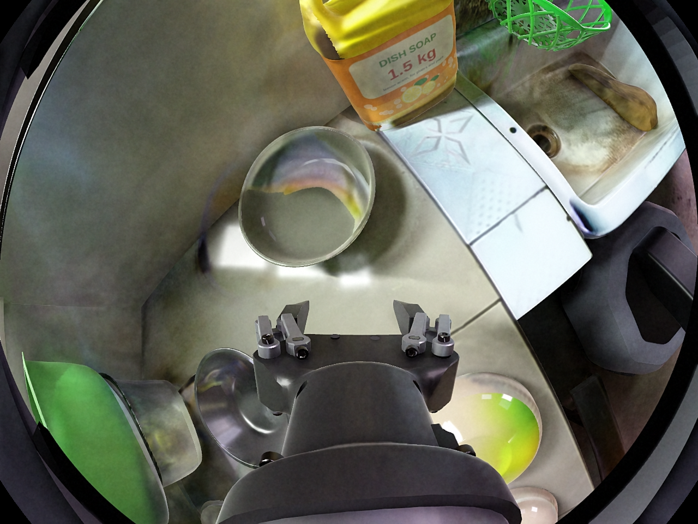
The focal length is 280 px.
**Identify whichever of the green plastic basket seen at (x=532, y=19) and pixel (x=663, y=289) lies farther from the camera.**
Probably pixel (x=663, y=289).

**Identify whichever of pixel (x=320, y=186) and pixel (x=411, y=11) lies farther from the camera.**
Probably pixel (x=320, y=186).

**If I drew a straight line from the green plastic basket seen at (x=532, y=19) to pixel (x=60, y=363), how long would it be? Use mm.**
About 711 millimeters.

